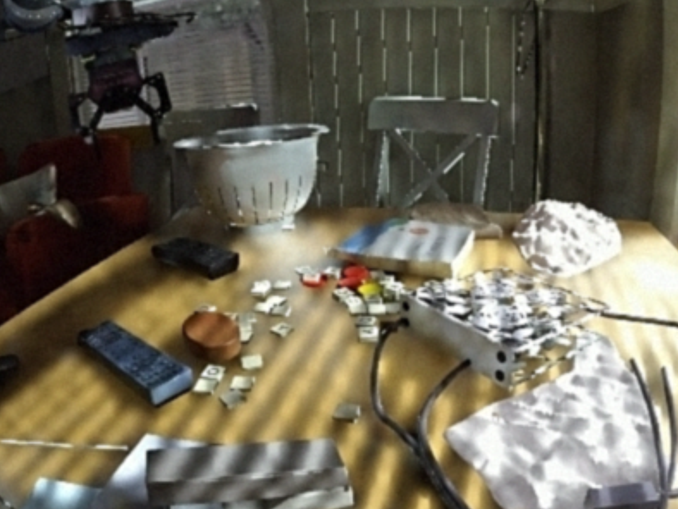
**Question:** So how far away from us is the black remote control at (207, 262) in this picture?
(A) 4 feet (B) 1 foot (C) 2 feet
**Answer:** C

**Question:** How far does the camera sit from point (412, 66)?
(A) 5 feet (B) 2 feet (C) 10 feet (D) 20 feet
**Answer:** A

**Question:** Point (412, 66) to the white openwork container at (456, 336), how far?
(A) 2 feet (B) 4 feet
**Answer:** B

**Question:** What's the depth to point (90, 73)? Round it.
**Answer:** 2 feet

